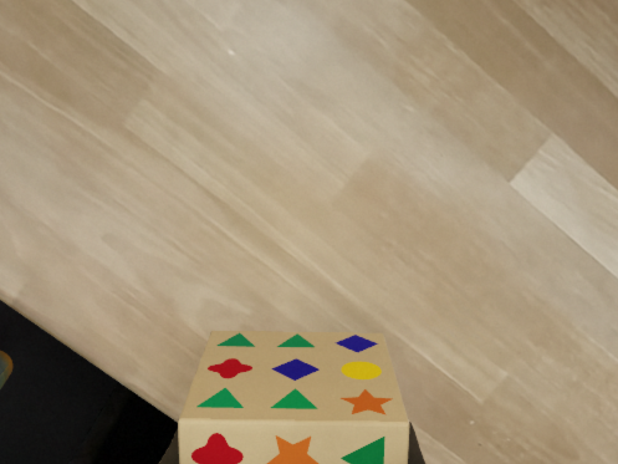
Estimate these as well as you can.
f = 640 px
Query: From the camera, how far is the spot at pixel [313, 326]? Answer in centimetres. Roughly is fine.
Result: Roughly 28 centimetres.
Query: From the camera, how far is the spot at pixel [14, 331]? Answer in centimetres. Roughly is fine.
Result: Roughly 107 centimetres.
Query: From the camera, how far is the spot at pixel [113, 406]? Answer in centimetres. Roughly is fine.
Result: Roughly 55 centimetres.
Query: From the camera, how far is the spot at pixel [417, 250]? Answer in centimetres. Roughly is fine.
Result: Roughly 27 centimetres.
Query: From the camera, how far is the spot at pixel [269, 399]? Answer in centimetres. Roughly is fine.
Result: Roughly 17 centimetres.
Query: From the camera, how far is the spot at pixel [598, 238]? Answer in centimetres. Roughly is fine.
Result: Roughly 27 centimetres.
